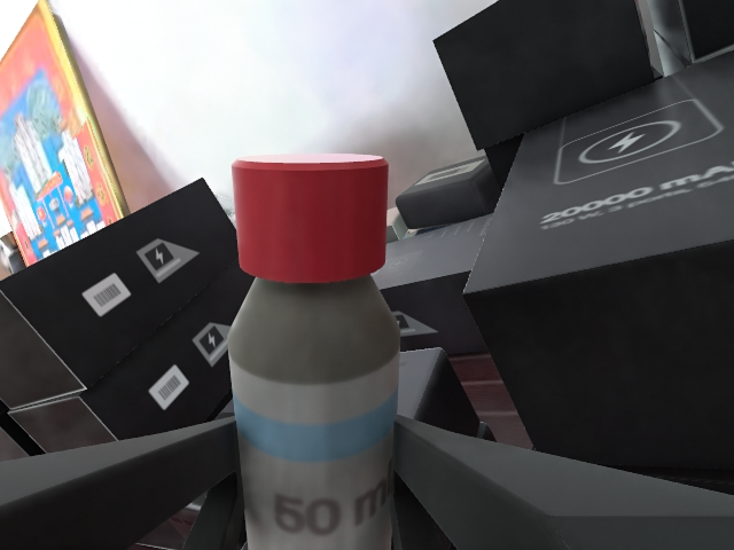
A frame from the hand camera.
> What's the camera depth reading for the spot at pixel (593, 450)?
14.5 centimeters
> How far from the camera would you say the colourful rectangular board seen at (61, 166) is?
68.4 centimeters
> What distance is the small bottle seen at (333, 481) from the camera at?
7.9 centimeters
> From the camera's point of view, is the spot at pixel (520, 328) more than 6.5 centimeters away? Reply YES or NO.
YES
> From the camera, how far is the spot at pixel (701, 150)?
14.2 centimeters
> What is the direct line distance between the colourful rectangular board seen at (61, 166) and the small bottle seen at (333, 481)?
81.5 centimeters
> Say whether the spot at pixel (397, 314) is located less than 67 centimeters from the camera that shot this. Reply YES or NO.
YES
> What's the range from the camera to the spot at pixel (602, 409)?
13.5 centimeters
